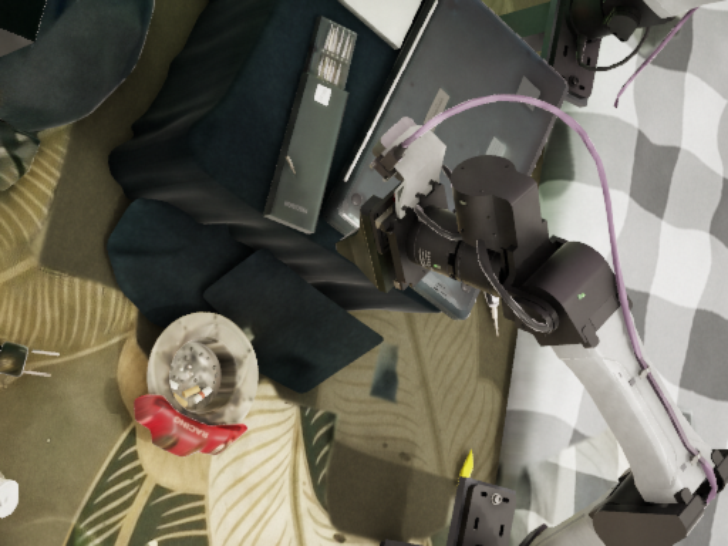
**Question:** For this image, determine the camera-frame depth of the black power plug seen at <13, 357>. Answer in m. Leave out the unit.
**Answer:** 1.53

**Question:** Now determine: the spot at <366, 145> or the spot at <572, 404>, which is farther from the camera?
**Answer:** spot at <572, 404>

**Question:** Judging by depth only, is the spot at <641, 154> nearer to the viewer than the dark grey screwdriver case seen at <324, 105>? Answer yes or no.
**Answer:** No

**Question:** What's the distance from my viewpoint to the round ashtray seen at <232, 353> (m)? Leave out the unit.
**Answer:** 1.67

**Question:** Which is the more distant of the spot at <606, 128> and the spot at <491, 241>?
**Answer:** spot at <606, 128>

